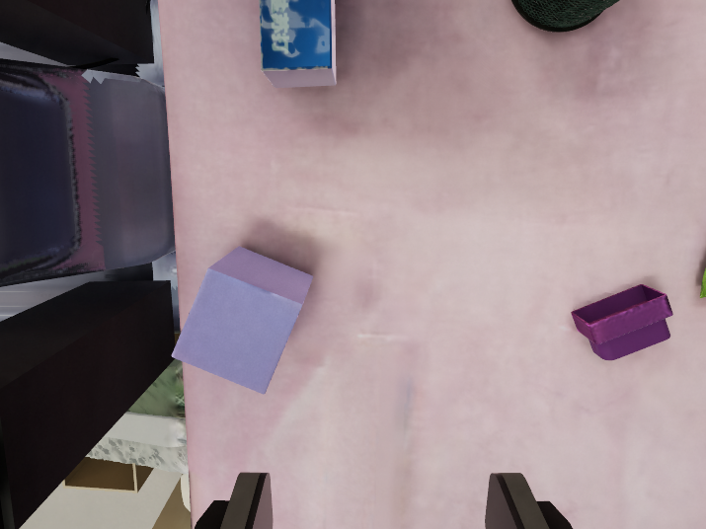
Does the lavender-blue cube fit in 52 mm of space side to side?

nope

